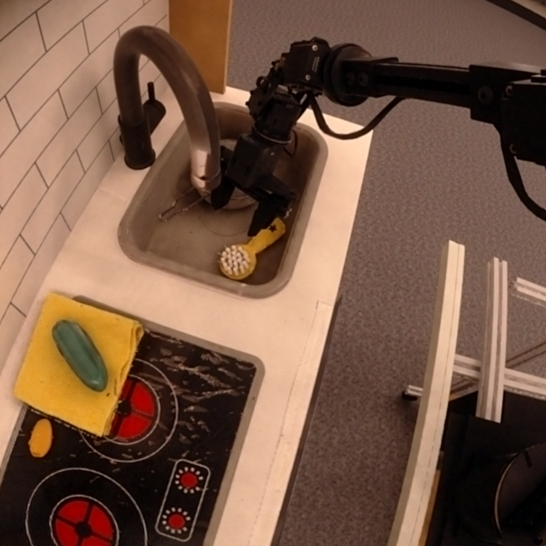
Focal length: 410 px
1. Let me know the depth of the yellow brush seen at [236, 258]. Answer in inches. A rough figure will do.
18 in.
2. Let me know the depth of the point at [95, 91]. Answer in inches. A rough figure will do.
13 in.
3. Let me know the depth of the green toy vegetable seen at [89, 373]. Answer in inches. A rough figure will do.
12 in.
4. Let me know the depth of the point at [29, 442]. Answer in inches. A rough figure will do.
11 in.
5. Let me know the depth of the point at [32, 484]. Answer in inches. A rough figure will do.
11 in.
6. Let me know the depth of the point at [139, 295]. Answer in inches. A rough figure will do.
15 in.
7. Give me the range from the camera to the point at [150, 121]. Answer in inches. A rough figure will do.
16 in.
